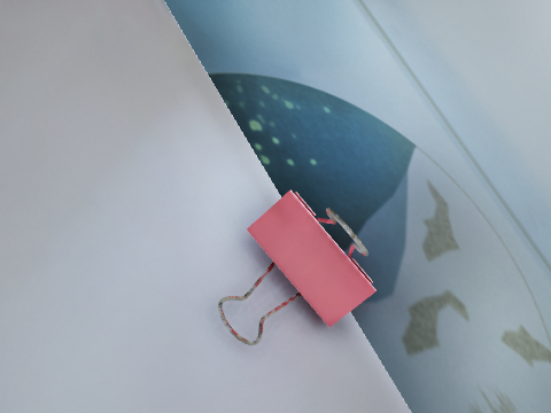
So how far away from us is point <43, 176> in this picture?
A) 22.2 cm
B) 34.2 cm
A
So how far away from us is point <134, 60> in this picture?
A) 27.2 cm
B) 59.7 cm
C) 287.9 cm
D) 131.1 cm
A
What distance is the pink binder clip located at <341, 280> from the camera at?
A) 23.6 cm
B) 42.0 cm
A
How much is the distance from the pink binder clip located at <341, 280> to point <357, 396>?
A) 4.3 cm
B) 8.9 cm
A
In this picture, how far from the camera is point <54, 374>?
A) 18.9 cm
B) 11.3 cm
C) 31.9 cm
D) 53.6 cm
A
